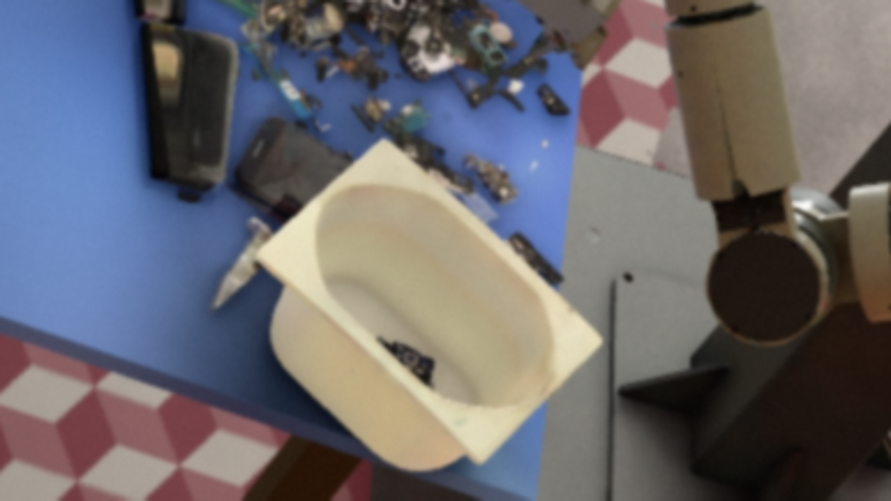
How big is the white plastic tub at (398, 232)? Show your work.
Actual size ≈ 20.3 cm
Opposite edges: (300, 210), (516, 426)
Size in the image = sqrt((516 - 300)^2 + (426 - 210)^2) = 305 px
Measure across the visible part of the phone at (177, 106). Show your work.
Actual size ≈ 6.5 cm
Opposite edges: (143, 103), (232, 113)
Size in the image = sqrt((232 - 143)^2 + (113 - 103)^2) = 90 px
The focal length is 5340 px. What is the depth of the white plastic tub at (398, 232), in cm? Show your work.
Distance from the camera = focal length * actual size / size in the image = 5340 * 20.3 / 305 = 355.4 cm
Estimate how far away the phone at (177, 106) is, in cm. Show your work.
Distance from the camera = focal length * actual size / size in the image = 5340 * 6.5 / 90 = 385.7 cm
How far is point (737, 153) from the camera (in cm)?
338.1
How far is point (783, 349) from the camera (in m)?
4.202
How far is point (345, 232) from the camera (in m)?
3.606
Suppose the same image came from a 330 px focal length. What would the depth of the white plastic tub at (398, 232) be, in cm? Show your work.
Distance from the camera = focal length * actual size / size in the image = 330 * 20.3 / 305 = 22.0 cm
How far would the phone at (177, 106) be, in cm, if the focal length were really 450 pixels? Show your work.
Distance from the camera = focal length * actual size / size in the image = 450 * 6.5 / 90 = 32.5 cm
